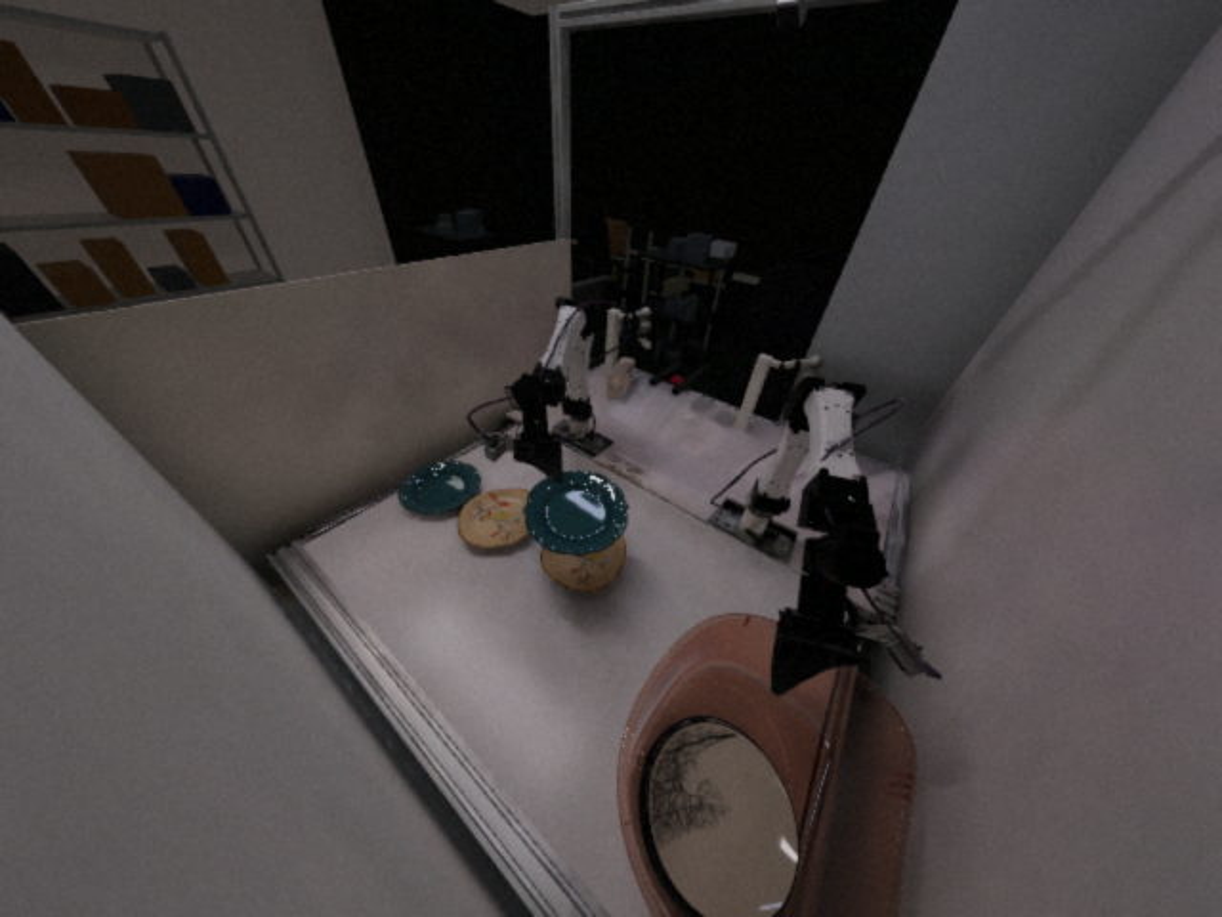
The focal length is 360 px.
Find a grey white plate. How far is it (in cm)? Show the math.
Location: (716, 872)
Opposite edges: (647, 818), (796, 818)
Apparent size = 796 − 647 = 149 px
Actual size ≈ 21.6 cm
Distance = focal length × actual size / apparent size = 360 × 21.6 / 149 = 52.2 cm
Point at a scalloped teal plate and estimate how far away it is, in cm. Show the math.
Location: (581, 524)
Opposite edges: (523, 506), (627, 519)
Apparent size = √((627 − 523)² + (519 − 506)²) = 105 px
Actual size ≈ 21.1 cm
Distance = focal length × actual size / apparent size = 360 × 21.1 / 105 = 72.3 cm
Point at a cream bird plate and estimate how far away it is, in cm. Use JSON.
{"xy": [491, 530], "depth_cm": 92.7}
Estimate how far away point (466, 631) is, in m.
0.743
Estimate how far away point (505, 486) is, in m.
1.064
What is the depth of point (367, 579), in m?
0.815
